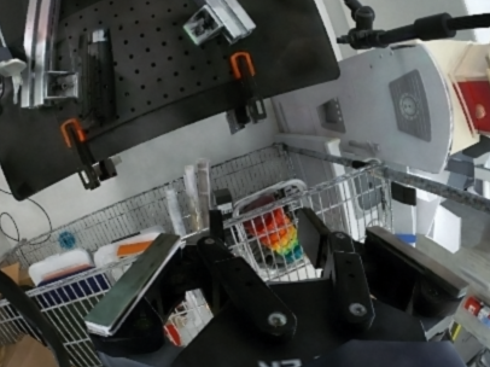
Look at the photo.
Q1. Is it point <164, 54> or point <437, 141> that's closer to the gripper fingers?
[A] point <164, 54> [B] point <437, 141>
A1. [A]

Q2. If you want to line up with point <441, 81>, is it a left or a right move?
[A] left [B] right
A2. [B]

Q3. Would point <441, 81> remain out ahead of the end effector after it moves 50 centimetres forward?
[A] No [B] Yes
A3. [A]

Q4. Q: Based on the wrist camera image, which vertical direction must the end effector shift to point directly at point <441, 81>?
[A] up [B] down
A4. [A]

